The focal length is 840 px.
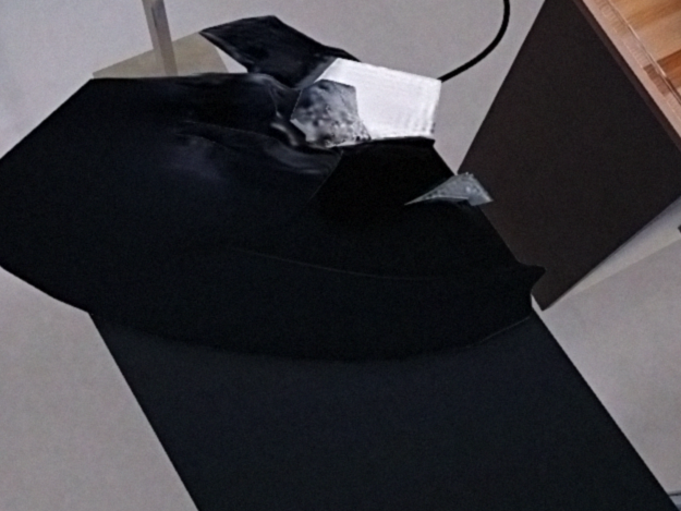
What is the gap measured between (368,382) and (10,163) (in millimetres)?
308

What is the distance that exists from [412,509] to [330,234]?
196 millimetres

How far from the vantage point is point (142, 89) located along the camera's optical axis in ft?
2.081

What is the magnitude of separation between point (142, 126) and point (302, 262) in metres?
0.159

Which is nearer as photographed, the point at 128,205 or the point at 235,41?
the point at 128,205

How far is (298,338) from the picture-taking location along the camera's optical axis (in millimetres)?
586

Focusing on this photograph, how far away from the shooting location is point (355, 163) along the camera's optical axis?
24.85 inches

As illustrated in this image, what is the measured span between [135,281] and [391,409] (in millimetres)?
200

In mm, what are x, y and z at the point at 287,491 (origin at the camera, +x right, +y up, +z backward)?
(-36, -159, -568)

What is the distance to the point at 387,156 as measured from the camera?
635 millimetres

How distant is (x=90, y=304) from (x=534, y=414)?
1.058 feet

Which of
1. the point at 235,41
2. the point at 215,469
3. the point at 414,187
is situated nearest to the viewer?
the point at 215,469

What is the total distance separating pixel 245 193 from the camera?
1.973 feet

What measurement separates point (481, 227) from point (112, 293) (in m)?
0.268

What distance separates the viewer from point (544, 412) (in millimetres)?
600

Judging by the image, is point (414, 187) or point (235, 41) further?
point (235, 41)

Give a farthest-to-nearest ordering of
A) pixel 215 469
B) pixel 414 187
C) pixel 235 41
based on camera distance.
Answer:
pixel 235 41 > pixel 414 187 > pixel 215 469

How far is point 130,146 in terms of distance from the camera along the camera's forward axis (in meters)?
0.609

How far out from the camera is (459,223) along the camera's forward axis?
61.1cm

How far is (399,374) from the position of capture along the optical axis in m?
0.600

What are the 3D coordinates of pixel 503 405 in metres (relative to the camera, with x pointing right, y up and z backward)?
(0.116, -0.107, -0.599)

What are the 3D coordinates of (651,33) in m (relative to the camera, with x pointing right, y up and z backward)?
(0.255, 0.183, -0.684)
